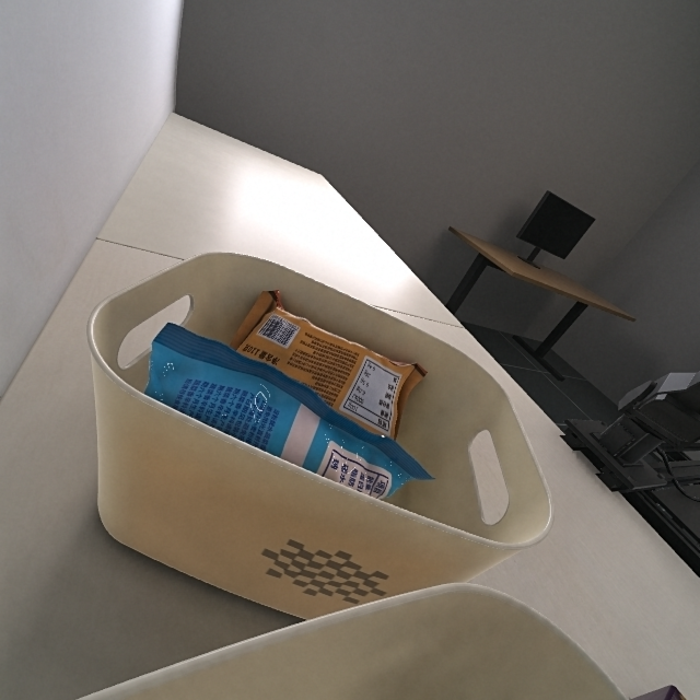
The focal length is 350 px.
[request] Find the distance between the surface at column 453, row 455 and the camera.
a. 50.8 cm b. 29.2 cm c. 9.7 cm d. 16.8 cm
[reply] b.
[request] Looking at this photo, is the surface at column 265, row 255 or the surface at column 98, row 121 farther from where the picture was taken?
a. the surface at column 265, row 255 b. the surface at column 98, row 121
[reply] a.
[request] Work out which of the surface at column 667, row 479 and the surface at column 308, row 642 is closer to the camera.
a. the surface at column 308, row 642 b. the surface at column 667, row 479
[reply] a.
[request] Report the depth value at the surface at column 213, row 236.
a. 36.9 cm b. 21.1 cm c. 64.5 cm
[reply] c.
[request] What's the depth to the surface at column 431, row 317?
a. 37.1 cm b. 78.0 cm c. 17.7 cm d. 163.7 cm
[reply] b.
[request] Give me the direct distance from the surface at column 265, row 255 to the surface at column 667, row 479.
a. 79.1 cm b. 48.8 cm
[reply] a.
